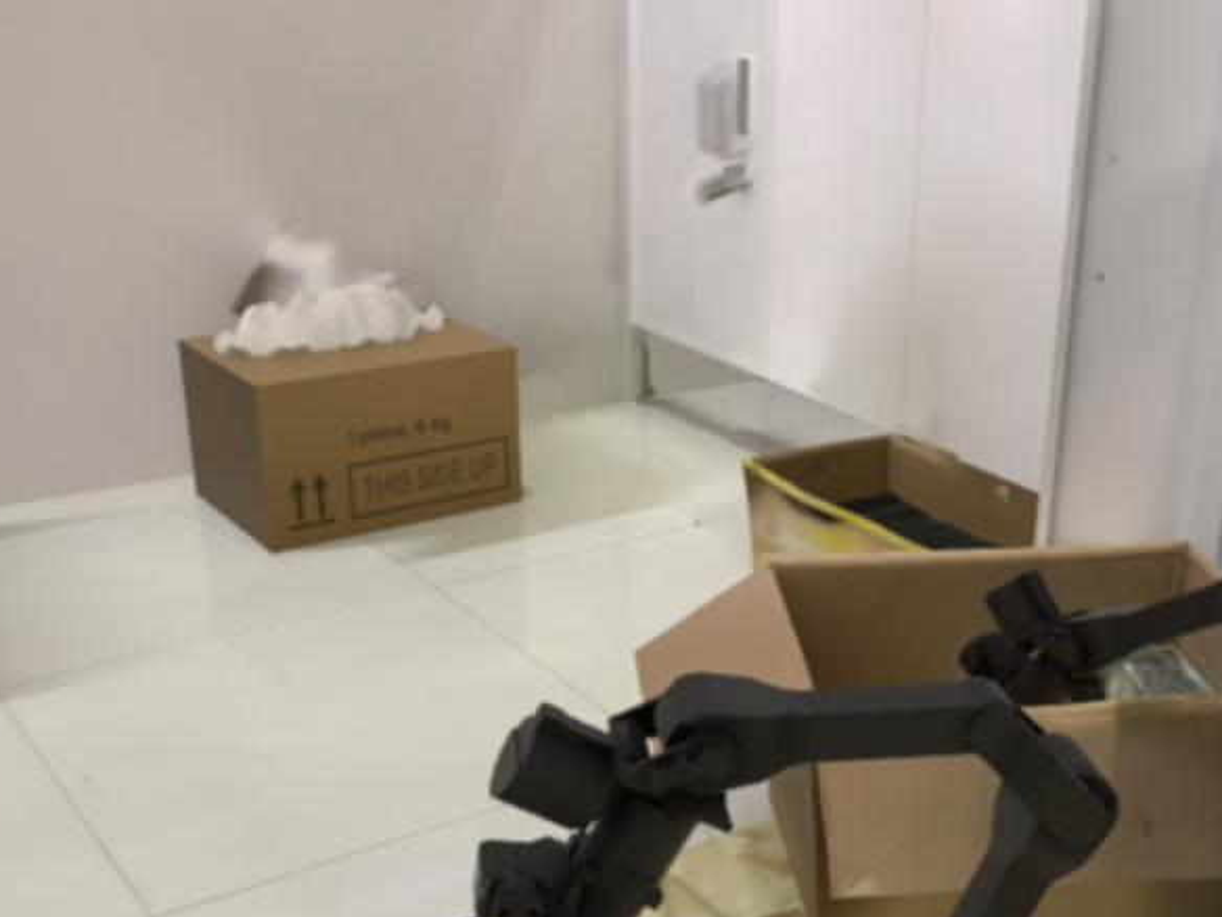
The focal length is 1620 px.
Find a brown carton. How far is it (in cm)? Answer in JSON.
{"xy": [293, 394], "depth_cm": 238.5}
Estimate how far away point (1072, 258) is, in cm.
176.6
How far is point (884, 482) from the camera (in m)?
2.54
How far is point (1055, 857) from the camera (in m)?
1.07
